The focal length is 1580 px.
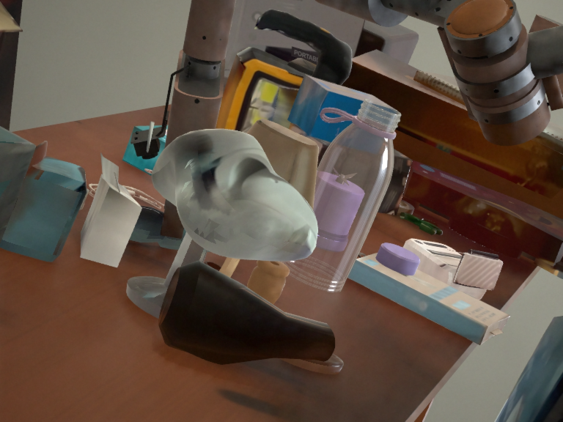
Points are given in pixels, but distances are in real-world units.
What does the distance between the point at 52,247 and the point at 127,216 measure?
90 mm

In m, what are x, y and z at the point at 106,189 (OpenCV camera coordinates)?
(-0.169, -0.021, 1.528)

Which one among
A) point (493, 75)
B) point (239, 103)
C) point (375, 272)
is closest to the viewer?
point (493, 75)

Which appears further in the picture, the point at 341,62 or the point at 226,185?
the point at 341,62

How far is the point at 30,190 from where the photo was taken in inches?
57.01

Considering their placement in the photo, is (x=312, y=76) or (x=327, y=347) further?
(x=312, y=76)

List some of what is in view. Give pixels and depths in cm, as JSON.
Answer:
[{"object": "clear plastic bottle", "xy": [365, 148], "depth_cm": 171.5}]

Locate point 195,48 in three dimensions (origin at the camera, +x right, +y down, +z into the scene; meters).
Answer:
(-0.085, -0.161, 1.571)

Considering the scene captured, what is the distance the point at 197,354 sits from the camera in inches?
54.75

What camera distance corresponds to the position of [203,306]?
135.5cm

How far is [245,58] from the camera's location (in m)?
2.20

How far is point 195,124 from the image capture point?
1.55 meters

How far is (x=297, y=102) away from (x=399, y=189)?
20.1 cm

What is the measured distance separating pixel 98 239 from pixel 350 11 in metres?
0.33

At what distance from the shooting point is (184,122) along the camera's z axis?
5.071ft

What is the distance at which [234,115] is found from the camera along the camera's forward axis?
219.1 centimetres

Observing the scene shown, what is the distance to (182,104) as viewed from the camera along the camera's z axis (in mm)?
1539

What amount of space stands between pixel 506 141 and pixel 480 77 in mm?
76
